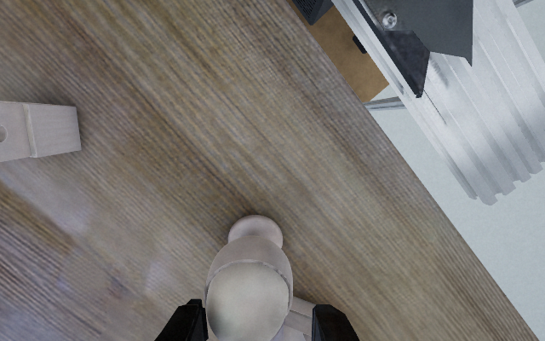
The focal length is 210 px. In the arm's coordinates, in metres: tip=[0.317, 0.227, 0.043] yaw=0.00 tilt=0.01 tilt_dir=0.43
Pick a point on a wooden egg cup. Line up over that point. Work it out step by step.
Wooden egg cup: pixel (247, 239)
Going straight down, the gripper lands at: (262, 259)
Gap right in the image ≈ -0.008 m
Gap up in the image ≈ 0.026 m
Image right, in the arm's axes = (cos(yaw), sin(yaw)) = (cos(0.00), sin(0.00)) = (1.000, 0.000)
Image up, in the arm's axes = (-sin(yaw), cos(yaw)) = (0.000, 1.000)
Move = gap right * image right + gap up * image up = -0.008 * (1.000, 0.000) + 0.026 * (0.000, 1.000) = (-0.008, 0.026) m
New position = tip + move = (0.317, 0.227) + (-0.008, 0.026) = (0.309, 0.253) m
Length of the move = sqrt((-0.008)^2 + 0.026^2) = 0.027 m
Lined up before the move (within 0.02 m)? 0.027 >= 0.02, so no
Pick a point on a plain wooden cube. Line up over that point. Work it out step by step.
Plain wooden cube: pixel (62, 134)
Going straight down, the gripper lands at: (262, 259)
Gap right in the image ≈ -0.127 m
Gap up in the image ≈ 0.084 m
Image right, in the arm's axes = (cos(yaw), sin(yaw)) = (cos(0.00), sin(0.00)) = (1.000, 0.000)
Image up, in the arm's axes = (-sin(yaw), cos(yaw)) = (0.000, 1.000)
Move = gap right * image right + gap up * image up = -0.127 * (1.000, 0.000) + 0.084 * (0.000, 1.000) = (-0.127, 0.084) m
New position = tip + move = (0.317, 0.227) + (-0.127, 0.084) = (0.190, 0.311) m
Length of the move = sqrt((-0.127)^2 + 0.084^2) = 0.152 m
Lined up before the move (within 0.02 m)? 0.152 >= 0.02, so no
